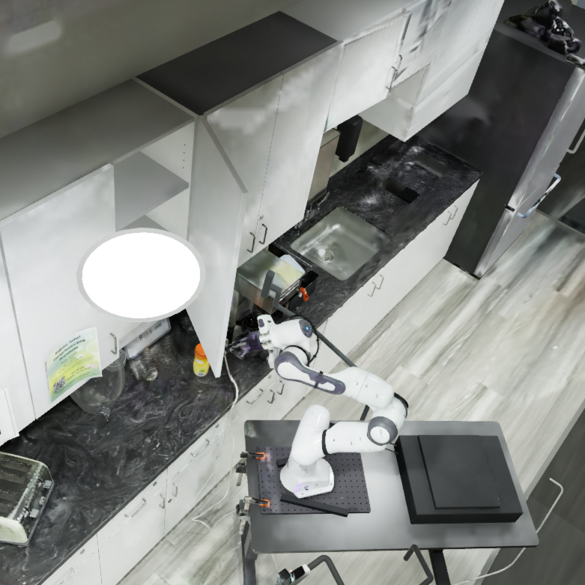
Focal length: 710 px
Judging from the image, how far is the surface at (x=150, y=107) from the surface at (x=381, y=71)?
1.28 m

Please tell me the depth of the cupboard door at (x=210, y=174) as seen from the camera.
2.30 m

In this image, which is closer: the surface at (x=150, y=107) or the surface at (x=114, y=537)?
The surface at (x=150, y=107)

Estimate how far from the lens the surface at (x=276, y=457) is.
3.02 m

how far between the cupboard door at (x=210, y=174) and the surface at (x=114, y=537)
1.62 m

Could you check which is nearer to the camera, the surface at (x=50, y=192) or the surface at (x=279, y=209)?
The surface at (x=50, y=192)

